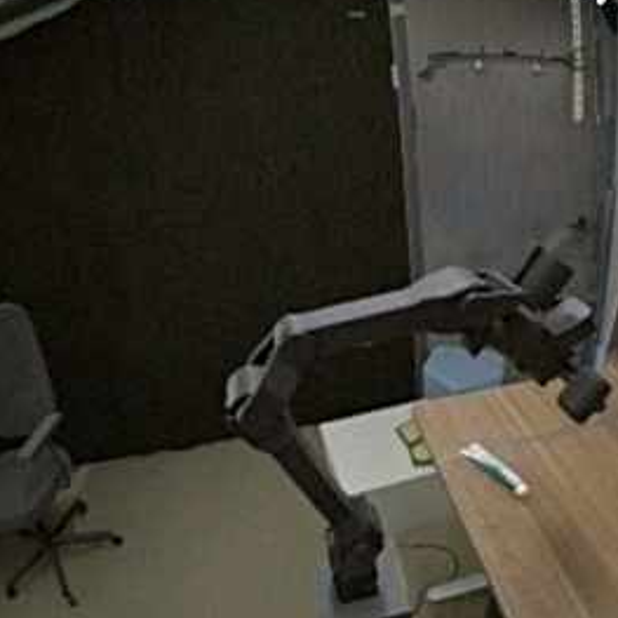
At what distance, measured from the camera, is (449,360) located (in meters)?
2.11

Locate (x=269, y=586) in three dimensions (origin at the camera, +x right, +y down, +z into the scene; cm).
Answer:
(-17.5, 102.3, 158.7)

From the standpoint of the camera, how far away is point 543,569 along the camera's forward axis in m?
0.60

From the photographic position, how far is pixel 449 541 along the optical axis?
5.370ft

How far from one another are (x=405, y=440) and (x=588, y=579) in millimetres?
1248

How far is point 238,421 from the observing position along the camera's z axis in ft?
1.56

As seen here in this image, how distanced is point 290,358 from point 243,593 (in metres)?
1.50

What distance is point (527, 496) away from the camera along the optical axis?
755mm

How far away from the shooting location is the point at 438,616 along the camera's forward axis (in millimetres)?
1338

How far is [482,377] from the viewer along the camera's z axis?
194.0 centimetres

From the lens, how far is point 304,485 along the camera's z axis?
0.54 m

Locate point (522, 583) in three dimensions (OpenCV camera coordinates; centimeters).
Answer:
(31.8, 41.2, 59.1)

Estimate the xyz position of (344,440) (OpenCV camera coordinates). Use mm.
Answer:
(140, 534, 1903)

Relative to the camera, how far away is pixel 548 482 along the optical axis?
2.541 feet
